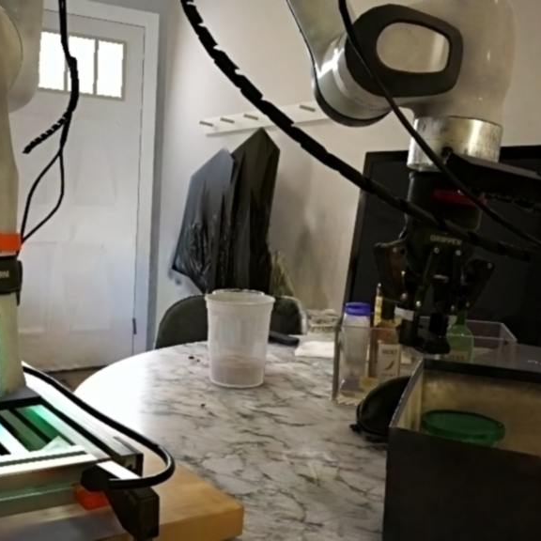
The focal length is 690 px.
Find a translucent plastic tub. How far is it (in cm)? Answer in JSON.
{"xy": [241, 336], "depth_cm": 109.1}
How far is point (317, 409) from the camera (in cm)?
101.1
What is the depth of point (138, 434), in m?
0.55
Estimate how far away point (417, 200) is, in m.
0.69
